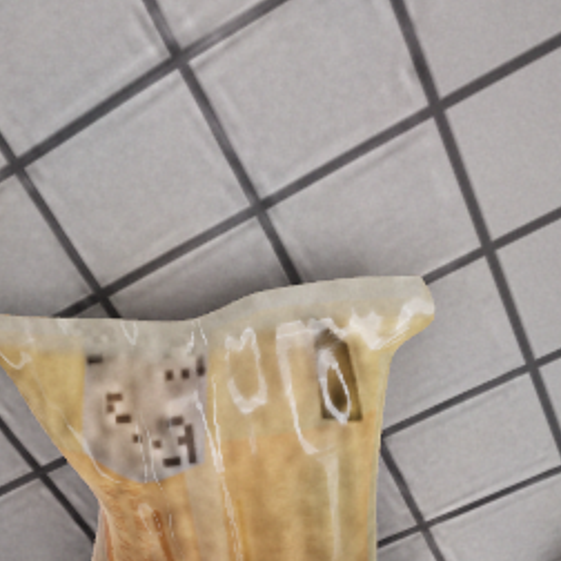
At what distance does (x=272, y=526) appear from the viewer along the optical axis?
10.4cm

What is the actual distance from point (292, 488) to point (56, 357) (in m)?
0.06

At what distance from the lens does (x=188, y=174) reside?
0.11m

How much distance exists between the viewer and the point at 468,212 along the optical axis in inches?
4.88

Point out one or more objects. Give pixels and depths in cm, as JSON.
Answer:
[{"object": "wrapped bread packet", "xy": [257, 502], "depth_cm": 10.1}]

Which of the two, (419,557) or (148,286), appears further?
(419,557)

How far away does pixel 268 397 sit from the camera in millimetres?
100

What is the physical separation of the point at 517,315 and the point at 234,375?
8.2cm

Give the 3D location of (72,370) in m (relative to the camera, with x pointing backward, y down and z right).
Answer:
(-0.099, 0.021, -0.049)

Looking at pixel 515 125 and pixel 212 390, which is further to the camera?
pixel 515 125

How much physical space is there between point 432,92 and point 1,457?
0.15 m

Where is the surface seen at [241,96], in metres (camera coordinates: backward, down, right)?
(-0.108, -0.042, -0.010)

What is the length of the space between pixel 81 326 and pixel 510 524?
0.484ft

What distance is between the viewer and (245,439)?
0.10m

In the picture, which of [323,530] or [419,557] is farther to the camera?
[419,557]

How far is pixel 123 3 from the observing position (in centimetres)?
9.8

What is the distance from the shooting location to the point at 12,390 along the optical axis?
0.393 ft

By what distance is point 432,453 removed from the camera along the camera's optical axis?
0.475ft
